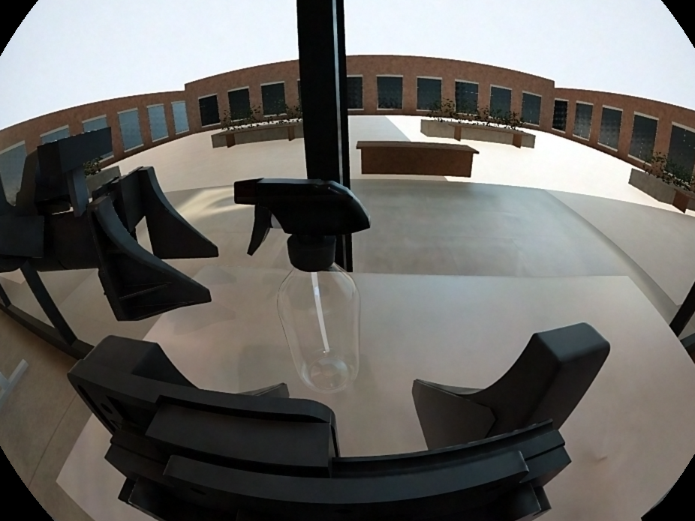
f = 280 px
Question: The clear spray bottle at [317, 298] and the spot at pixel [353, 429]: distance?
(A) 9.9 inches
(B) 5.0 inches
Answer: (B)

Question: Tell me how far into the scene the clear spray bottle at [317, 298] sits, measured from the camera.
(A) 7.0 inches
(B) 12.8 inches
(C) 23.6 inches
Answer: (A)

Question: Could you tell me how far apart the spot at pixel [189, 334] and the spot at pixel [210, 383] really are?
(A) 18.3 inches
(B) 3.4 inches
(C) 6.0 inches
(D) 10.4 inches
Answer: (B)

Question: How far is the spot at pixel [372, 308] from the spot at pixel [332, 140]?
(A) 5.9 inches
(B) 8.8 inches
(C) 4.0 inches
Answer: (B)

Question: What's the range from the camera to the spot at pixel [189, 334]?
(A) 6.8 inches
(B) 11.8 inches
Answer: (B)

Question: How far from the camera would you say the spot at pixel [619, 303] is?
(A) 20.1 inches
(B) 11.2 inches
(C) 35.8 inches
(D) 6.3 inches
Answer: (B)

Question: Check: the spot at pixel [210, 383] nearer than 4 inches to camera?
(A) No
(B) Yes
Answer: (A)

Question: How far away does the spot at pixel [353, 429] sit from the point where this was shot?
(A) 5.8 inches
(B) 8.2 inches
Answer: (B)

